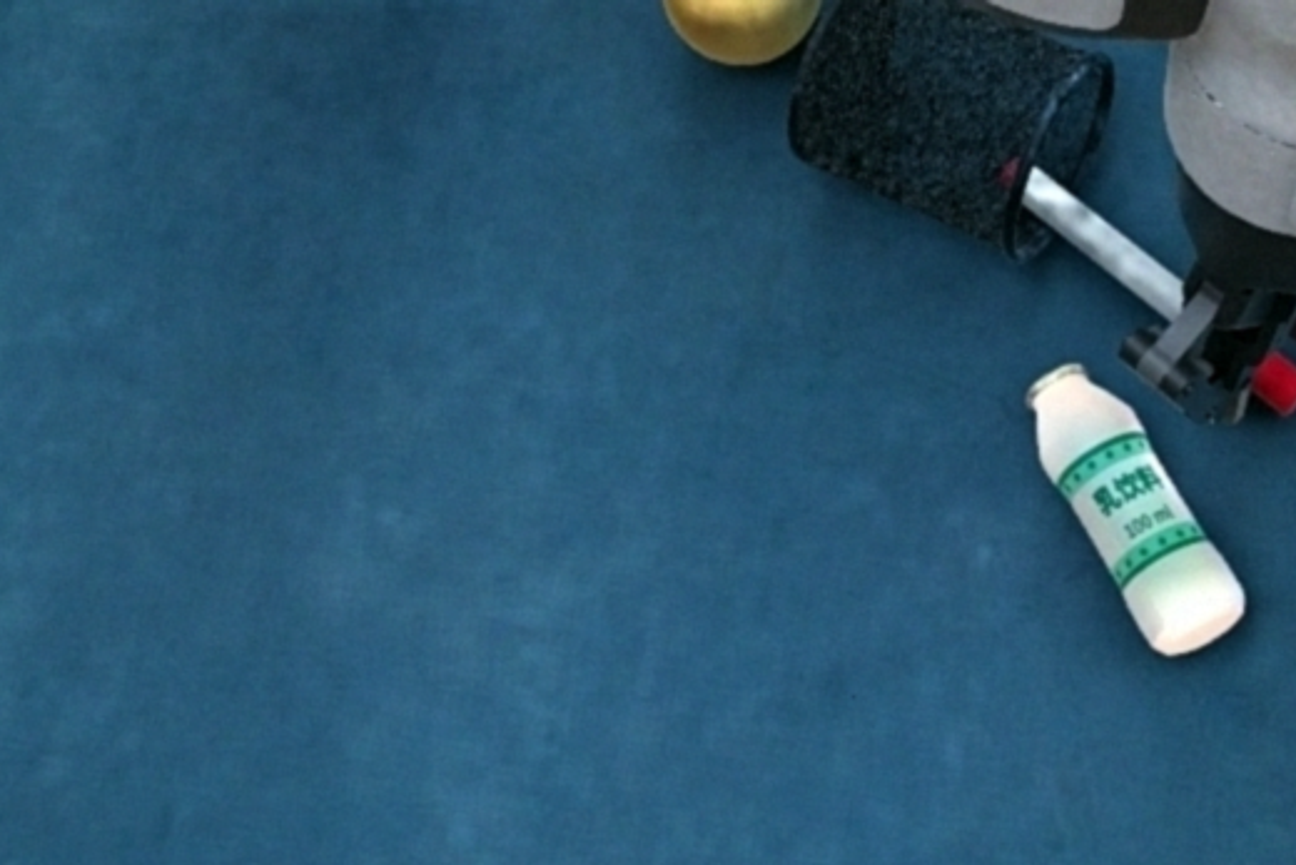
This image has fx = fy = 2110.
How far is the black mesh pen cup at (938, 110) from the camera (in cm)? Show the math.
Actual size ≈ 12.3 cm
Edge pixels: (802, 60), (1088, 167)
Size in pixels = sqrt((1088 - 802)^2 + (167 - 60)^2) = 305 px
Distance from the camera = focal length * actual size / size in pixels = 2110 * 12.3 / 305 = 85.1 cm
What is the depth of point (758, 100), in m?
0.866
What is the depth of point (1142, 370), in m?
0.666
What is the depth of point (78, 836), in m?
0.808
